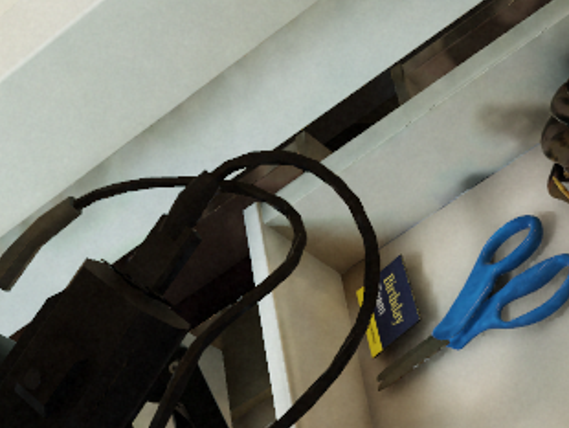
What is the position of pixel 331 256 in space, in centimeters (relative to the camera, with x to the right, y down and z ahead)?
(2.8, 2.5, 77.6)

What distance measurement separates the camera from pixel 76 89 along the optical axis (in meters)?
0.61

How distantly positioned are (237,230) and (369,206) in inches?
18.87

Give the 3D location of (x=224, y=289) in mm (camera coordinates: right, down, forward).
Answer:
(-56, 71, 1245)

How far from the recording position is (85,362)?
1.251ft

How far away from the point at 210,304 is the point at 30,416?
86.6 centimetres

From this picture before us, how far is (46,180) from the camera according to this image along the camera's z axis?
0.66 meters

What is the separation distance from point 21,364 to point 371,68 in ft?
1.05

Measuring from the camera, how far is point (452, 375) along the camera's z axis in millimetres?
693

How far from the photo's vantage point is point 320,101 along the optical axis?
26.63 inches

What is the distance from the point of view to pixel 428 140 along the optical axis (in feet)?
2.34

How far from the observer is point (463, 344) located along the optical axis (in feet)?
2.27

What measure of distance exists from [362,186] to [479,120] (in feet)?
0.26

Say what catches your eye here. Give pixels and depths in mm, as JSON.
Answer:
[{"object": "blue scissors", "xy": [465, 322], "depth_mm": 691}]

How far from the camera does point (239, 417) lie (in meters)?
0.86
